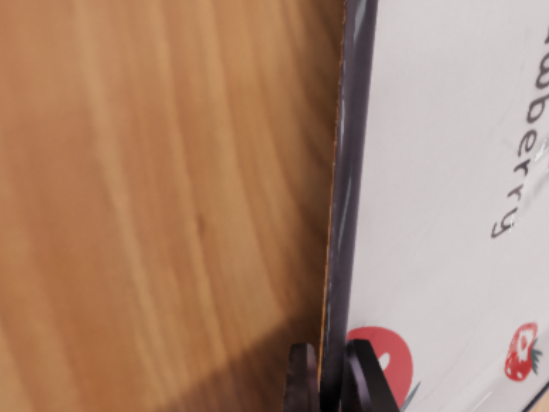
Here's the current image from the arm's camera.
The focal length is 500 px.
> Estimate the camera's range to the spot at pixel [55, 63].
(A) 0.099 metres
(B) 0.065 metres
(B)
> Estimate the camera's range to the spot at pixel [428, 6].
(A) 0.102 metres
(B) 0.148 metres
(A)
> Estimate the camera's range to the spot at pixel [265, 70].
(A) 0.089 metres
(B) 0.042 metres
(A)
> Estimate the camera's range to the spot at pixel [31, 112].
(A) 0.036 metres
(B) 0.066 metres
(B)
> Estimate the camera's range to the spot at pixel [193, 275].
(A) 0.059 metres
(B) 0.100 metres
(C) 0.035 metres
(B)
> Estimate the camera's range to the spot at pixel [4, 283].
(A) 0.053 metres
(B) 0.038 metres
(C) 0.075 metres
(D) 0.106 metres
(C)
